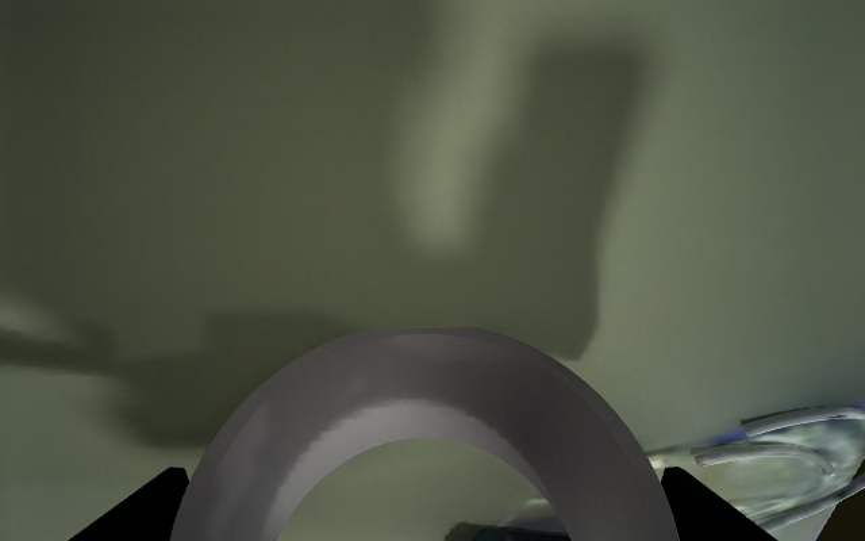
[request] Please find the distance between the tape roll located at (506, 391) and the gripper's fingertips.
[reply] About 0.029m.
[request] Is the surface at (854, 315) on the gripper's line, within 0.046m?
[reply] No.
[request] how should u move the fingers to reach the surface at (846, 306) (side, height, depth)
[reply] 0.099m to the right, 0.028m up and 0.028m forward, relative to the hand.
